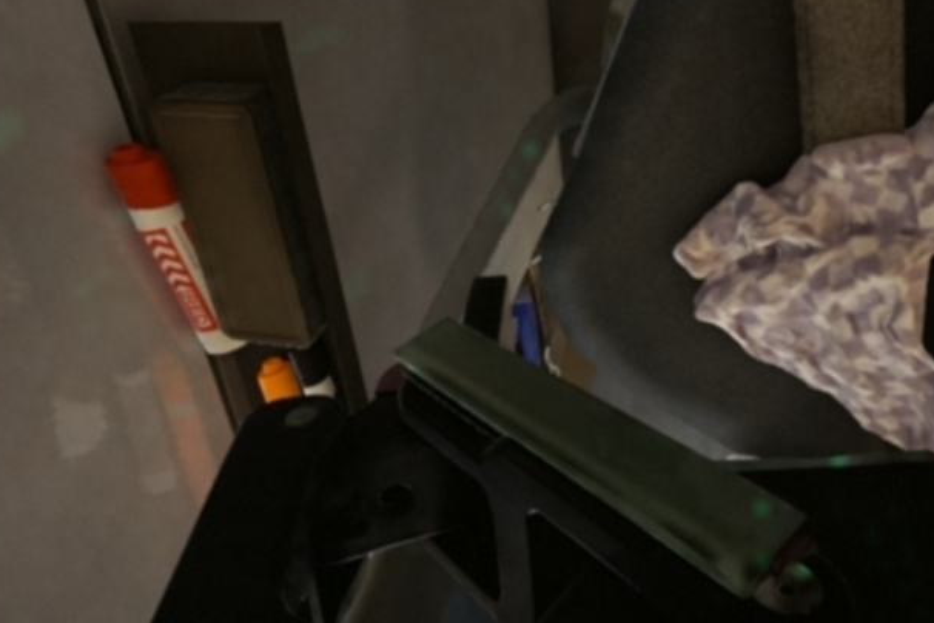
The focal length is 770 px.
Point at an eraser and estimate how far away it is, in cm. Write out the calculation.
Location: (242, 181)
Edges: (205, 81), (270, 343)
Span in pixels = sqrt((270 - 205)^2 + (343 - 81)^2) = 270 px
Physical span ≈ 12.9 cm
Depth = focal length * physical span / span in pixels = 770 * 12.9 / 270 = 36.8 cm
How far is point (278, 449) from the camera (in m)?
0.10
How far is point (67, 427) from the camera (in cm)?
32.3
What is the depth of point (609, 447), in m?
0.08
